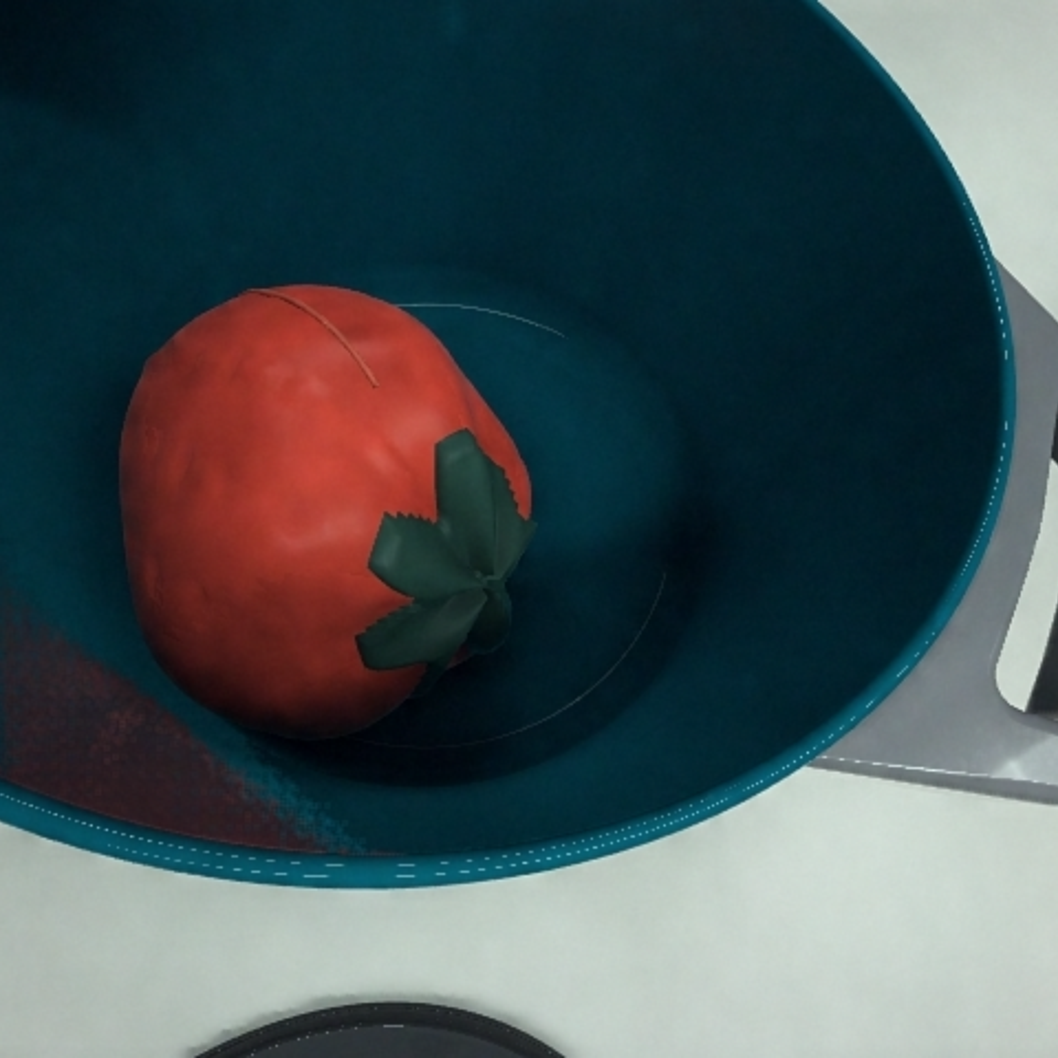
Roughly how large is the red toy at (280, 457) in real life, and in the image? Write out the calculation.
Real span ~ 5.6 cm
Edge pixels: (199, 315), (417, 696)
Span in the image = sqrt((417 - 199)**2 + (696 - 315)**2) = 439 px
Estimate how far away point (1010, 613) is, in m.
0.052
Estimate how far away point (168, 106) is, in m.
0.086
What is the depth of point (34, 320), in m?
0.081
